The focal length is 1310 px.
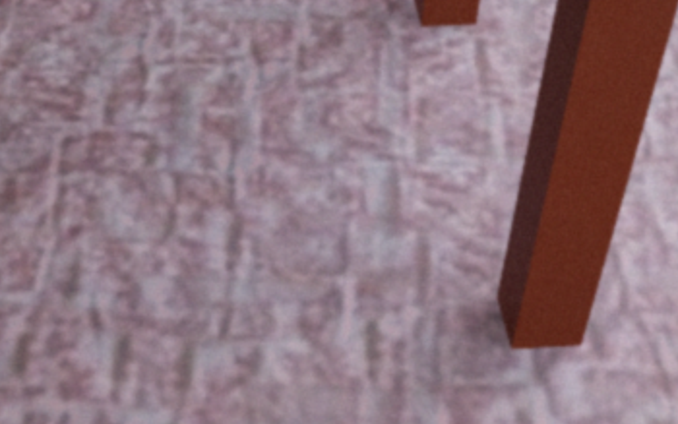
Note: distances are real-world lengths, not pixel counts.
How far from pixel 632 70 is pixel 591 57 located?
3.3 centimetres

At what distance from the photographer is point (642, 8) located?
88.3 centimetres

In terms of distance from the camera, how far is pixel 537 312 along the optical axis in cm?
108.3

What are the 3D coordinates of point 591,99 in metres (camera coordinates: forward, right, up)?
(0.931, 0.175, 0.077)

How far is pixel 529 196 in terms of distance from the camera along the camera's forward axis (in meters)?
1.035

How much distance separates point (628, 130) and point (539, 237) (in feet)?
0.373

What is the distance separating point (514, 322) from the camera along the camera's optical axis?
1.099 metres

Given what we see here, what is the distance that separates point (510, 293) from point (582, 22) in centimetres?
29.2

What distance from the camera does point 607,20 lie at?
88.5 cm

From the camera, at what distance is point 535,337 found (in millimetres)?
1106

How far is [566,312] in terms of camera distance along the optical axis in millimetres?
1088

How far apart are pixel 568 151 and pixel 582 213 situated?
67 mm

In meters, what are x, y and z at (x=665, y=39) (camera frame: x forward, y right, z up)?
(0.903, 0.218, 0.115)

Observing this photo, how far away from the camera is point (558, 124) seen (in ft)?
3.121

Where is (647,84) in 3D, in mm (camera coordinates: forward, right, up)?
(928, 212, 88)

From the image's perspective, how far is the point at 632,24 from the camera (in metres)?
0.890
